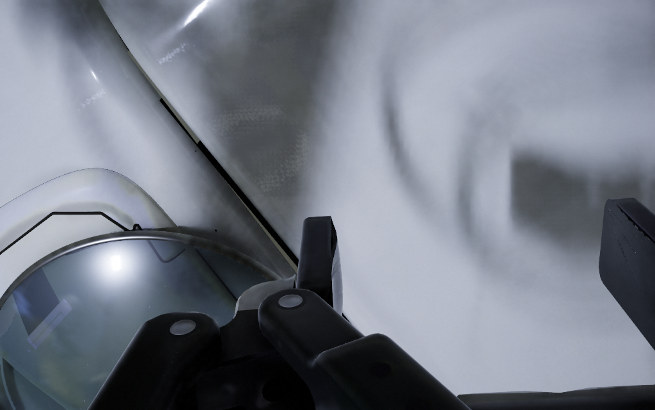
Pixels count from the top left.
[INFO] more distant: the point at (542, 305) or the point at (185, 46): The point at (542, 305)
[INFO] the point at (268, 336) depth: 0.114 m
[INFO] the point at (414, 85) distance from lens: 0.309 m
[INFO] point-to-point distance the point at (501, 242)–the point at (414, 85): 0.095 m
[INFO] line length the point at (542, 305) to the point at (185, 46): 0.226 m
